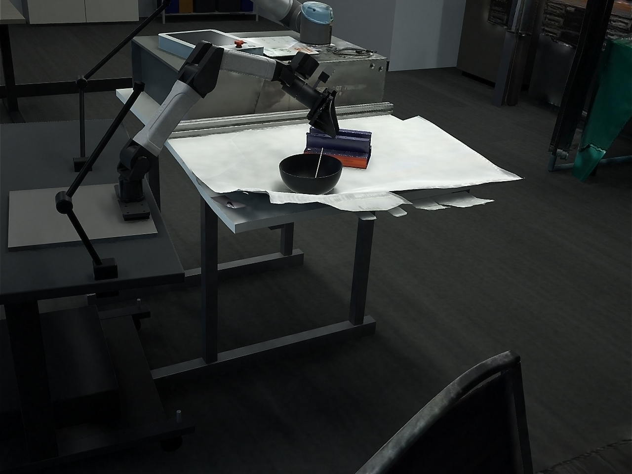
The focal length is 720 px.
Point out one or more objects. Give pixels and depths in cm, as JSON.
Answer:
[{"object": "white sheet", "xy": [253, 167], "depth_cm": 206.7}]

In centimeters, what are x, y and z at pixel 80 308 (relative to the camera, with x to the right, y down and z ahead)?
(-84.7, 25.9, 258.5)

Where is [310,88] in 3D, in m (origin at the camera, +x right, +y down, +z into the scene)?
(-0.015, -0.422, 2.040)

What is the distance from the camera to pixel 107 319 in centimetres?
273.0

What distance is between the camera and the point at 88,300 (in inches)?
115.61

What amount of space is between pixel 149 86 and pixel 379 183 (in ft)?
3.551

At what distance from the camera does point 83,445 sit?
212.6cm

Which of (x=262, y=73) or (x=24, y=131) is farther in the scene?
(x=24, y=131)

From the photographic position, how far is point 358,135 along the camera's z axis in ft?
7.044

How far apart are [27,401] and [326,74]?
47.76 inches

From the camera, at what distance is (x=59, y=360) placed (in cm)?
230.9

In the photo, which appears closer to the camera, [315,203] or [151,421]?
[315,203]

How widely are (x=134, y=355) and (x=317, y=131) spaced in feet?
3.431

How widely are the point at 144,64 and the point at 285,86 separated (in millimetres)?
826

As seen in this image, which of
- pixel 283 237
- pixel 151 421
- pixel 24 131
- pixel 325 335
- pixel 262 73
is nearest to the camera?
pixel 262 73

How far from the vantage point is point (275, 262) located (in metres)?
3.318

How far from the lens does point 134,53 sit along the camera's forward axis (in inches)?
103.74

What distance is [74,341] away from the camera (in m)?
2.403
